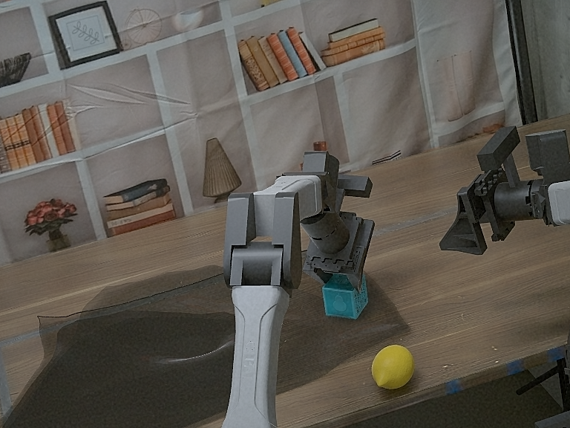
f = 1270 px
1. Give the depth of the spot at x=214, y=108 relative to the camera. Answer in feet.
Approx. 7.8 ft
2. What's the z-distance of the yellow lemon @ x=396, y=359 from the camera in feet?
Approx. 6.0 ft
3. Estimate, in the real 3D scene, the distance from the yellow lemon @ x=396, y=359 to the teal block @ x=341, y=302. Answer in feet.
Approx. 0.7 ft
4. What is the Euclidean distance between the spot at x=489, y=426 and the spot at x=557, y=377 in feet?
Approx. 0.7 ft
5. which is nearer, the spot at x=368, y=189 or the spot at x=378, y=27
The spot at x=368, y=189
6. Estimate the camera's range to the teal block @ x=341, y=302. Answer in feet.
Approx. 6.7 ft
